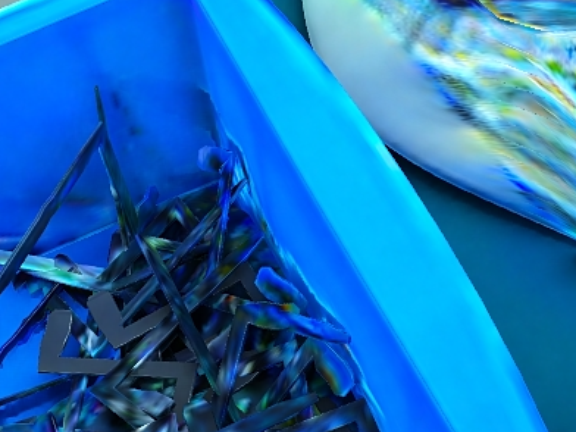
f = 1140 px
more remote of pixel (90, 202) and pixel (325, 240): pixel (90, 202)
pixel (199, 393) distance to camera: 7.8 inches
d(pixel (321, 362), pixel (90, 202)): 2.8 inches
